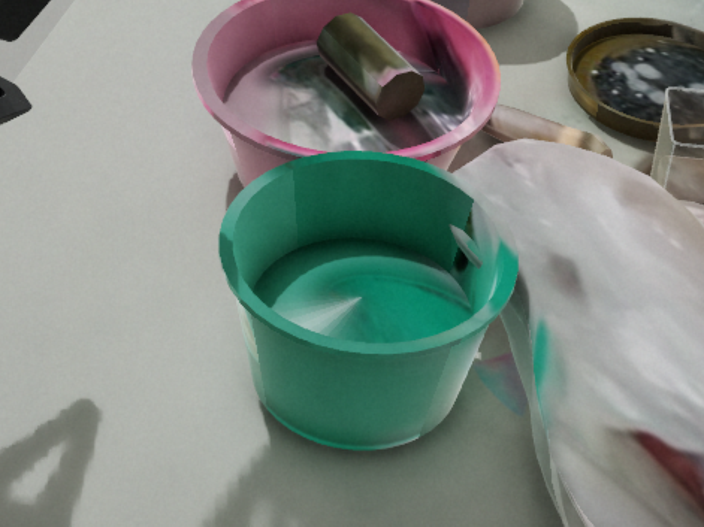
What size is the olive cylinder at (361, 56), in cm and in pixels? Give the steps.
Actual span ≈ 6.5 cm
Edge pixels: (327, 23), (413, 108)
Apparent span = √((413 − 327)² + (108 − 23)²) = 121 px
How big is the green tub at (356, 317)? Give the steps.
Actual span ≈ 13.5 cm
Edge pixels: (279, 422), (418, 159)
Apparent span = √((418 − 279)² + (422 − 159)²) = 297 px
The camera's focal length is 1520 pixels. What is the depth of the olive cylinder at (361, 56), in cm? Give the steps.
Depth = focal length × actual span ÷ apparent span = 1520 × 6.5 ÷ 121 = 81.7 cm
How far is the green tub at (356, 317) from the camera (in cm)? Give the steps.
Depth = focal length × actual span ÷ apparent span = 1520 × 13.5 ÷ 297 = 69.1 cm
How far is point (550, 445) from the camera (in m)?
0.595
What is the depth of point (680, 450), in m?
0.589
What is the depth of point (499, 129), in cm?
82.6
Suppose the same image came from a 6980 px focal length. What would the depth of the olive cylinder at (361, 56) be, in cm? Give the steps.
Depth = focal length × actual span ÷ apparent span = 6980 × 6.5 ÷ 121 = 375.0 cm
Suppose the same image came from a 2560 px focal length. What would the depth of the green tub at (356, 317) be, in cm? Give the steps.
Depth = focal length × actual span ÷ apparent span = 2560 × 13.5 ÷ 297 = 116.4 cm
